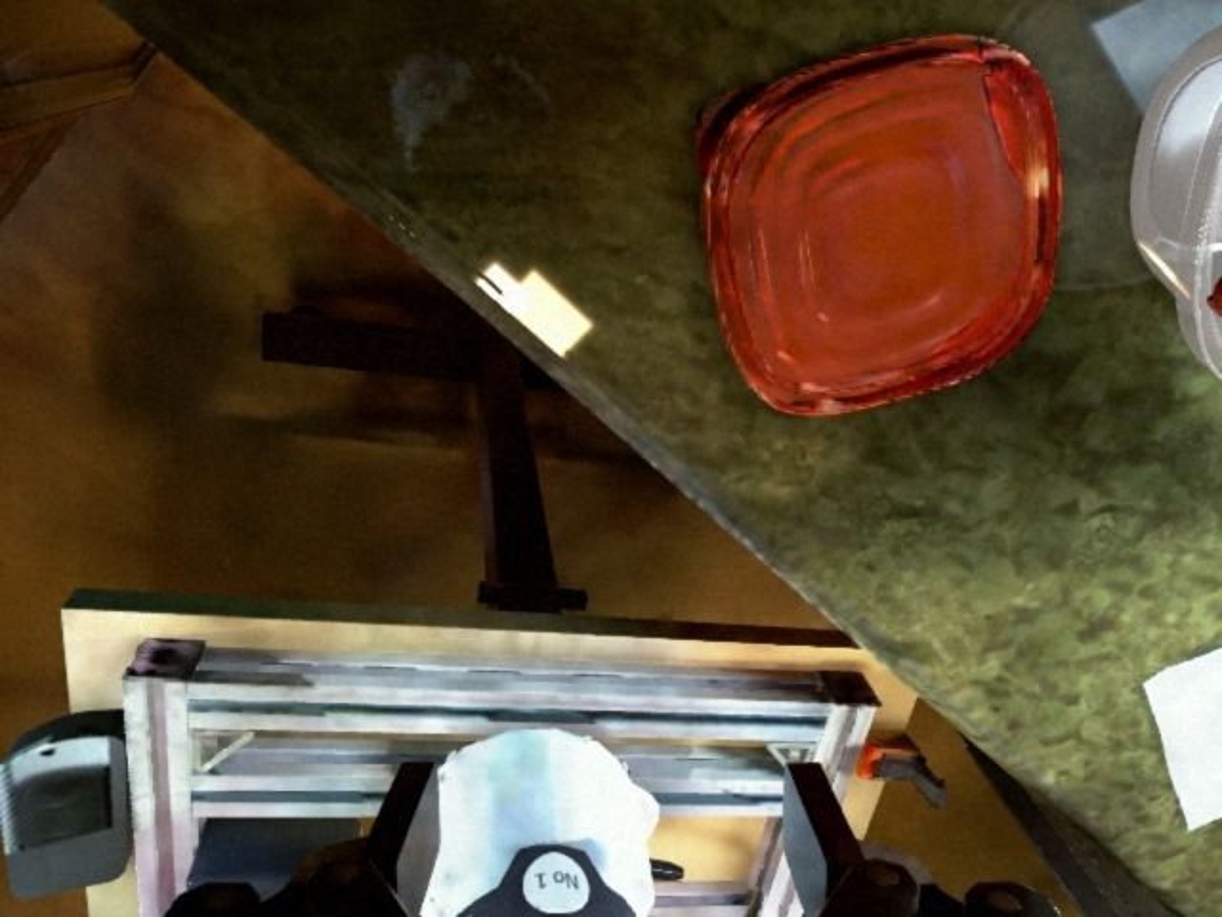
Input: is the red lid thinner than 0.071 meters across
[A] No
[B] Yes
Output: [A] No
